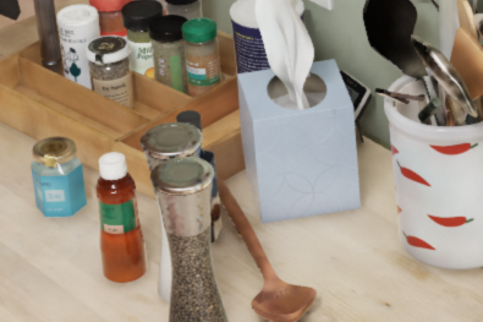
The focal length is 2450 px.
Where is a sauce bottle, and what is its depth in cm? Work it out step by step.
Pixel: (129, 255)
Opposite edges: (99, 230), (140, 226)
Size in the image = √((140 - 99)² + (230 - 226)²) = 41 px
Real size ≈ 4.5 cm
Depth = focal length × real size / size in the image = 2450 × 4.5 / 41 = 268.9 cm
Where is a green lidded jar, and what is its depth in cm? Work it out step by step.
Pixel: (206, 65)
Opposite edges: (185, 68), (220, 65)
Size in the image = √((220 - 185)² + (68 - 65)²) = 35 px
Real size ≈ 4.1 cm
Depth = focal length × real size / size in the image = 2450 × 4.1 / 35 = 287.0 cm
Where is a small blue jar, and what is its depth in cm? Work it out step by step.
Pixel: (66, 189)
Opposite edges: (34, 191), (84, 185)
Size in the image = √((84 - 34)² + (191 - 185)²) = 50 px
Real size ≈ 5.7 cm
Depth = focal length × real size / size in the image = 2450 × 5.7 / 50 = 279.3 cm
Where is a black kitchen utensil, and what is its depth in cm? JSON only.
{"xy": [398, 22], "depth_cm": 261.5}
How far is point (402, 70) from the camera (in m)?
2.61
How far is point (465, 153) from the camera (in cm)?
252.0
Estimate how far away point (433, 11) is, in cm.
268.1
